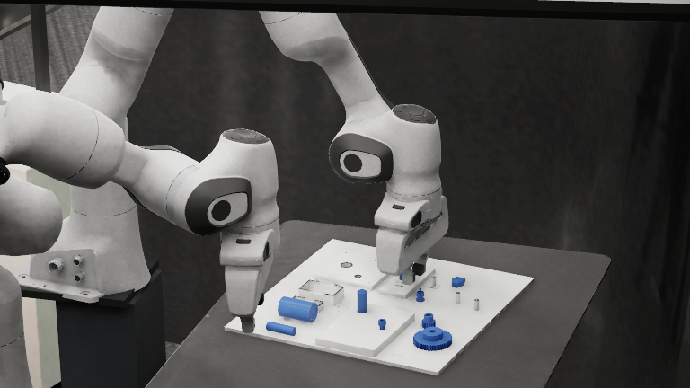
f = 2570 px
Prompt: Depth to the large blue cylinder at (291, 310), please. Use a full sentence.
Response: In camera coordinates, the large blue cylinder at (291, 310) has a depth of 14 ft.

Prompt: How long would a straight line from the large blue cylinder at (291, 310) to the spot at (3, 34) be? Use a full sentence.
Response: The Euclidean distance from the large blue cylinder at (291, 310) to the spot at (3, 34) measures 6 ft.

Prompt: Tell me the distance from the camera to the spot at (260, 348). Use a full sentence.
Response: The depth of the spot at (260, 348) is 14 ft.

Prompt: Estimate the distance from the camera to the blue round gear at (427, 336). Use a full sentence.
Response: The distance between the lens and the blue round gear at (427, 336) is 13 ft.

